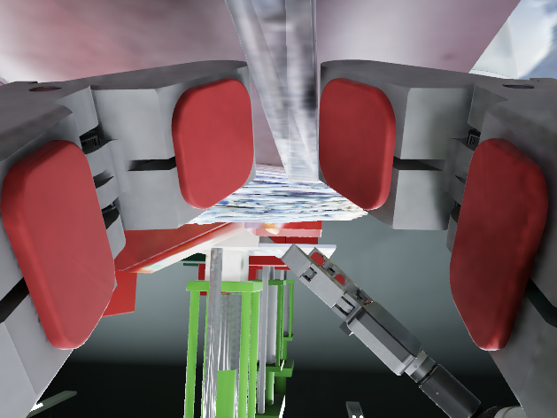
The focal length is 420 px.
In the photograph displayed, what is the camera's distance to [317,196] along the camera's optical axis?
0.421m

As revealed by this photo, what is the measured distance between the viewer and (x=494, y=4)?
0.137 m

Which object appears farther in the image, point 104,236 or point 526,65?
point 526,65

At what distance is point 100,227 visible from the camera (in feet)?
0.250

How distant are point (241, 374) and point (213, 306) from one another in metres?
0.244

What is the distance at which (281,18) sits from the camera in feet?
0.299

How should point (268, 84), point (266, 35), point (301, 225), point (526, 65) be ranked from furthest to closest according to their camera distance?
1. point (526, 65)
2. point (301, 225)
3. point (268, 84)
4. point (266, 35)

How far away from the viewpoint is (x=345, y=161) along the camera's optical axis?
0.370 feet

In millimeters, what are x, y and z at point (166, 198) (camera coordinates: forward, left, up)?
(104, 27, 2)

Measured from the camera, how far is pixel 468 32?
0.152 m

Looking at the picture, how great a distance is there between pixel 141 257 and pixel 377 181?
1062 millimetres

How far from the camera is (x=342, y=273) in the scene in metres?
0.808

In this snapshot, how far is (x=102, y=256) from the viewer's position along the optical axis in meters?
0.076

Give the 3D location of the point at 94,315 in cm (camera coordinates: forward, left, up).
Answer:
(7.3, 3.1, -1.8)

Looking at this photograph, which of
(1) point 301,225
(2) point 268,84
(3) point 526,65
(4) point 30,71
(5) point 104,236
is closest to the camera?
(5) point 104,236

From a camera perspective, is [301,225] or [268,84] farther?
[301,225]

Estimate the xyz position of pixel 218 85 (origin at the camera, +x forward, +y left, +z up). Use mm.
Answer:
(107, 15, 30)

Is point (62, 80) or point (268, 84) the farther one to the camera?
point (62, 80)

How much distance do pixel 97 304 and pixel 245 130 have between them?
0.065 meters

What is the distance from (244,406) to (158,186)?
1.372m

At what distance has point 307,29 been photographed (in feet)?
0.312

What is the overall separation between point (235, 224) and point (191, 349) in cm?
50.5

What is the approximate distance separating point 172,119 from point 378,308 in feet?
2.326
